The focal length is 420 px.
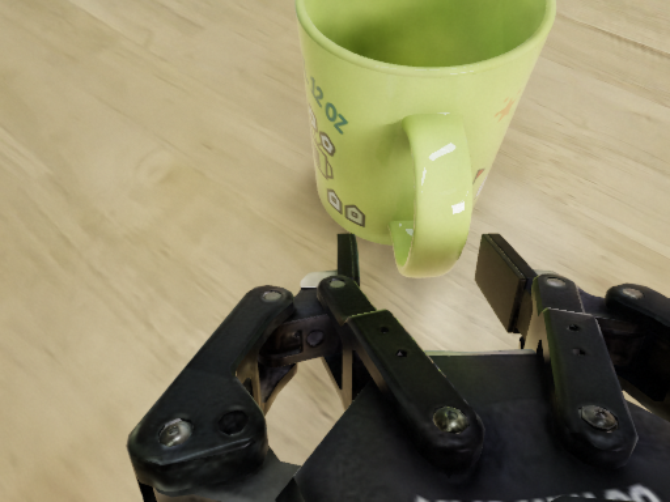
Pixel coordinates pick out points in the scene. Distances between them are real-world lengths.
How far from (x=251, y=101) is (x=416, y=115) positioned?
15.6 centimetres

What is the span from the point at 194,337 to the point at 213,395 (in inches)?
4.12

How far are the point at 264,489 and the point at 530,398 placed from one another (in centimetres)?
5.4

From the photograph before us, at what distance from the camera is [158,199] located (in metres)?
0.221

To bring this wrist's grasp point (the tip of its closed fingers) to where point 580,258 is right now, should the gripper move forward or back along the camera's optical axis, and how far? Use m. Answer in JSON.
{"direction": "forward", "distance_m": 0.024}

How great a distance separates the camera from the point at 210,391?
0.085 m

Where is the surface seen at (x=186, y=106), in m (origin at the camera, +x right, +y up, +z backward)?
(-0.091, 0.088, -0.257)

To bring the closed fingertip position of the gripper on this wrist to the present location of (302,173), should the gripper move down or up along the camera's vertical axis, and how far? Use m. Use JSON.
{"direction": "up", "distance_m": 0.043}

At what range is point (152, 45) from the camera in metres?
0.291

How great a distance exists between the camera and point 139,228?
0.695 ft

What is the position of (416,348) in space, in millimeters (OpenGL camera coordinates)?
(17, -21, -89)

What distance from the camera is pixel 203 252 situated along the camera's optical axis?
20.3 cm

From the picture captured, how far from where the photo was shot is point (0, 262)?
0.671ft

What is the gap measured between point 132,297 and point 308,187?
0.327ft

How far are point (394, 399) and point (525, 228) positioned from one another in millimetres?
154

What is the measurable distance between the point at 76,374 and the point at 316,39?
0.528 ft

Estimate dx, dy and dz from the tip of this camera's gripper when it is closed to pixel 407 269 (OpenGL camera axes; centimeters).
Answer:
(-0.7, -0.6, 2.2)

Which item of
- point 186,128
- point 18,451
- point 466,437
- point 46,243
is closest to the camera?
point 466,437

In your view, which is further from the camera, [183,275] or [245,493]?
[183,275]

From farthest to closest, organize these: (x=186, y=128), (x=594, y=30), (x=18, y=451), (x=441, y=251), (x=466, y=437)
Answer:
(x=594, y=30) > (x=186, y=128) > (x=18, y=451) > (x=441, y=251) > (x=466, y=437)

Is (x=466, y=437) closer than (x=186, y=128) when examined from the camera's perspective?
Yes

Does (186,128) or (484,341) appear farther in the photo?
(186,128)

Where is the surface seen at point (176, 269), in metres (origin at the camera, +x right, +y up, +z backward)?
(-0.075, -0.009, -0.199)

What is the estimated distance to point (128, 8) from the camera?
316 millimetres

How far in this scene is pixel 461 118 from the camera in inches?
5.19

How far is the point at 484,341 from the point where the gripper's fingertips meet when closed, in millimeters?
48

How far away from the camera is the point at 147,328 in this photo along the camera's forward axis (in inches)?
7.25
